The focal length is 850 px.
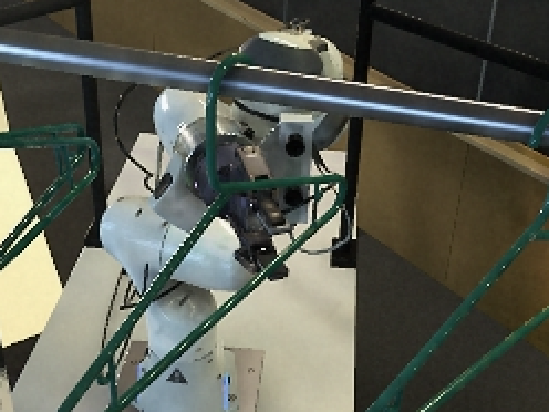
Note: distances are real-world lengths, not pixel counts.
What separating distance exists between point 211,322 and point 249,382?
0.861m

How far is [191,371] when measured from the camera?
1388 millimetres

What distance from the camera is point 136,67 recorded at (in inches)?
25.41

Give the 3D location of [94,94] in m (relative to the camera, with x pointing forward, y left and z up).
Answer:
(1.779, 0.356, 0.223)

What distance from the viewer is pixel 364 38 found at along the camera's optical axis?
5.434ft

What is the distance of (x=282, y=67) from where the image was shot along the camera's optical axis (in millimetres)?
989

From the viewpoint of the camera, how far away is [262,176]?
0.844 meters

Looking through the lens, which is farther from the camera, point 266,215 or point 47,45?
point 266,215

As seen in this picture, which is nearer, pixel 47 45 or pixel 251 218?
pixel 47 45

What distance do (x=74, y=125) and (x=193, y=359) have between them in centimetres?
56.4

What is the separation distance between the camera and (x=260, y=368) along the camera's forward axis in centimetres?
158.7

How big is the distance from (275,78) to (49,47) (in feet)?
0.557

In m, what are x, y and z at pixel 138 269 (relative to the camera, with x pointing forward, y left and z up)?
(1.310, 0.201, -0.096)

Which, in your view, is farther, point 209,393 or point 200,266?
point 209,393

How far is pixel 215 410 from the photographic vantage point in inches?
57.05

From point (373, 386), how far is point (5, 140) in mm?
2058

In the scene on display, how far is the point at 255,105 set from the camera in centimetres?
101.5

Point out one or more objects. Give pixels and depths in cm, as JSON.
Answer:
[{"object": "green hanger", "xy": [153, 289], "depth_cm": 63.5}]
